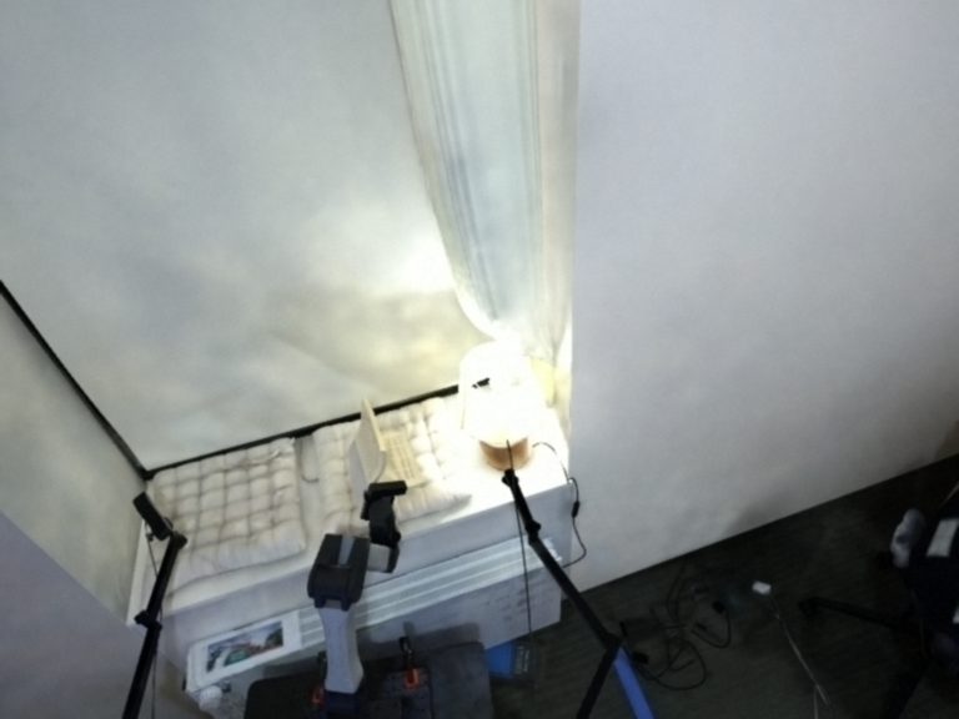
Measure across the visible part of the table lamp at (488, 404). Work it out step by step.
Actual size ≈ 25.5 cm
Edge pixels: (457, 402), (546, 410)
Size in the image = √((546 - 457)² + (410 - 402)²) = 89 px
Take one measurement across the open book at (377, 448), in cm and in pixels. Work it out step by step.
Actual size ≈ 17.7 cm
Edge pixels: (348, 460), (405, 437)
Size in the image = √((405 - 348)² + (460 - 437)²) = 61 px
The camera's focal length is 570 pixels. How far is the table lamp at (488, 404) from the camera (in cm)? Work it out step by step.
Distance from the camera = focal length · actual size / size in the image = 570 · 25.5 / 89 = 163.3 cm
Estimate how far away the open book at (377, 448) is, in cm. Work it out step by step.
Distance from the camera = focal length · actual size / size in the image = 570 · 17.7 / 61 = 165.4 cm
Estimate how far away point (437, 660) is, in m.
1.337
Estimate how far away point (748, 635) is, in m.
2.026
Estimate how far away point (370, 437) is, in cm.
156.0
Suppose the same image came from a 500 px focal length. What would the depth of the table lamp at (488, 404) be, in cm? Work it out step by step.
Distance from the camera = focal length · actual size / size in the image = 500 · 25.5 / 89 = 143.3 cm
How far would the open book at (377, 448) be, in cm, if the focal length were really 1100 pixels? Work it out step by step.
Distance from the camera = focal length · actual size / size in the image = 1100 · 17.7 / 61 = 319.2 cm
